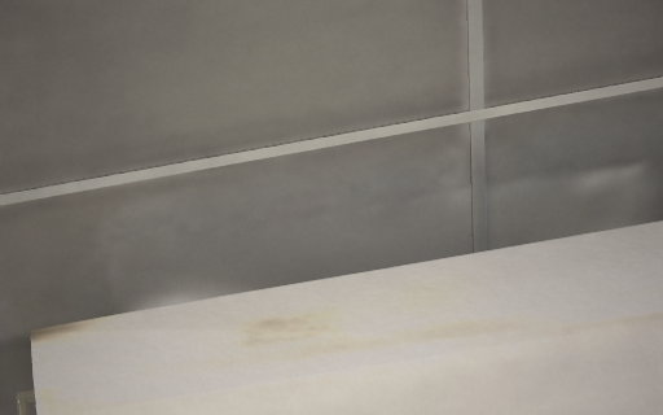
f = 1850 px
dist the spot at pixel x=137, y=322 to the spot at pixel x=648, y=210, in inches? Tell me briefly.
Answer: roughly 7.0 inches
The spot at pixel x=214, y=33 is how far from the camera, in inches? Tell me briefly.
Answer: Looks like 19.6 inches.
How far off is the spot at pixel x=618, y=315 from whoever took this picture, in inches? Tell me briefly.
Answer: Around 18.5 inches.
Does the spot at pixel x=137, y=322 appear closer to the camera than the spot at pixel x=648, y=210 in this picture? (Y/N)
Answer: Y
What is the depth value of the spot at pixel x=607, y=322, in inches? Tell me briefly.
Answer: Roughly 18.5 inches from the viewpoint.
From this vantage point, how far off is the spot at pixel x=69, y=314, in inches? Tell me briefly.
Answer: That's 21.8 inches.
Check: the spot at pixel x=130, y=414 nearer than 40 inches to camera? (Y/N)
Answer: Y
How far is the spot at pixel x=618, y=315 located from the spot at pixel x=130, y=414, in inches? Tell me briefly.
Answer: That's roughly 5.0 inches.
